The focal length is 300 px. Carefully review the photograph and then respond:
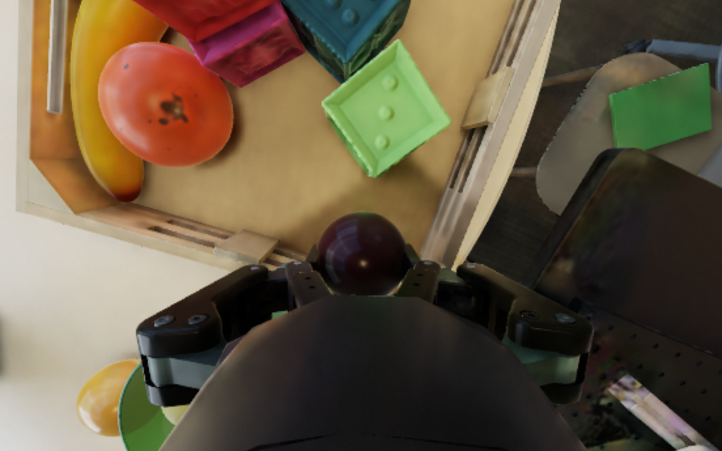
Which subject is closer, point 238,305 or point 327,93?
point 238,305

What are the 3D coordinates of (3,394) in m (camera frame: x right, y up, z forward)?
(-0.351, -0.165, 0.290)

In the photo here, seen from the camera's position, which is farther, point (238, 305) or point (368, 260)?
point (368, 260)

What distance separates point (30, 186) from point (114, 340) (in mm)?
159

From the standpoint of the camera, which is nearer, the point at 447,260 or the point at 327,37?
the point at 327,37

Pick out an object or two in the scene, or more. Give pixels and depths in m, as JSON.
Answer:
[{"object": "magenta block", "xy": [251, 50], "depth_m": 0.180}, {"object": "green block", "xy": [370, 126], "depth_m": 0.176}]

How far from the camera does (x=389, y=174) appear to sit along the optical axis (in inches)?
9.12

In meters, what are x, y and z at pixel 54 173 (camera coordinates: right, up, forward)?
(-0.197, 0.034, 0.192)

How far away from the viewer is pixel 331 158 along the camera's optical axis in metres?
0.23

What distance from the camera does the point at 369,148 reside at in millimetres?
179

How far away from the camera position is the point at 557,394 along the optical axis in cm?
9.3

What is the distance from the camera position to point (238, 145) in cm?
22.8

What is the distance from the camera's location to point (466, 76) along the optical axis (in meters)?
0.21

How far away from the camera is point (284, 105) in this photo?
0.22 m

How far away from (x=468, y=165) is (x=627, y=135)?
0.92m

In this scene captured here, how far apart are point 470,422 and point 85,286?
345 mm

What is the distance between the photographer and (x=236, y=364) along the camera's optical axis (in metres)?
0.05

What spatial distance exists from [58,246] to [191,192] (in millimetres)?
133
